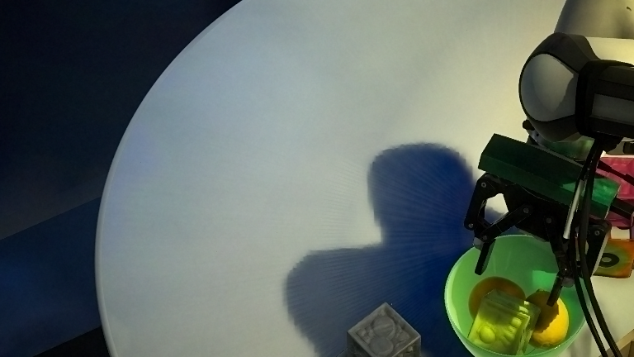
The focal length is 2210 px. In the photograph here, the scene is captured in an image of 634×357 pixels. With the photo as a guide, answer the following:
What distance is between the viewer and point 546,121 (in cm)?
201.9

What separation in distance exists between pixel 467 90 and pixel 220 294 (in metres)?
0.391

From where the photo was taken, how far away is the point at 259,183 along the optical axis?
248.2 cm

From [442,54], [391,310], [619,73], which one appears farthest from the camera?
[442,54]

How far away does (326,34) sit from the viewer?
260.6 cm

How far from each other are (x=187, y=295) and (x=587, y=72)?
614 millimetres

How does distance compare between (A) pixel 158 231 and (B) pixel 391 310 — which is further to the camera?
(A) pixel 158 231

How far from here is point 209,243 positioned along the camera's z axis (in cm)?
243.6

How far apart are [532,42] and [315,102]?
0.267m

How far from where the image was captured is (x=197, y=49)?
259.6 centimetres

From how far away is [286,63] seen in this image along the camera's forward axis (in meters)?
2.581

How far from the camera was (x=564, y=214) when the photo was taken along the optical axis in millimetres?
2210

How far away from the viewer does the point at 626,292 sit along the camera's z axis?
2388 millimetres

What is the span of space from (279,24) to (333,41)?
0.069 metres

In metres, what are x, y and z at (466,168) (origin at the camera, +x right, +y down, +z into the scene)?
(0.169, -0.011, 2.488)

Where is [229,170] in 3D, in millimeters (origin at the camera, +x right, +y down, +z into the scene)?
(-99, -9, 2493)

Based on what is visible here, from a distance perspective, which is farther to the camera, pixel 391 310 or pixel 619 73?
pixel 391 310

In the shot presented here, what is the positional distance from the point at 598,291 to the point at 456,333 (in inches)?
6.47

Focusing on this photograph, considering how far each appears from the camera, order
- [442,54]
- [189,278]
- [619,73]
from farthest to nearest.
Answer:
[442,54] > [189,278] > [619,73]

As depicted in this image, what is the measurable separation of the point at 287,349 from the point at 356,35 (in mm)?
438

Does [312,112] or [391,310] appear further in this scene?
[312,112]

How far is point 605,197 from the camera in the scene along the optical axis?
6.888 ft

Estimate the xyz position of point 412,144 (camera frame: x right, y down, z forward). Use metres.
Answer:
(0.108, -0.039, 2.509)
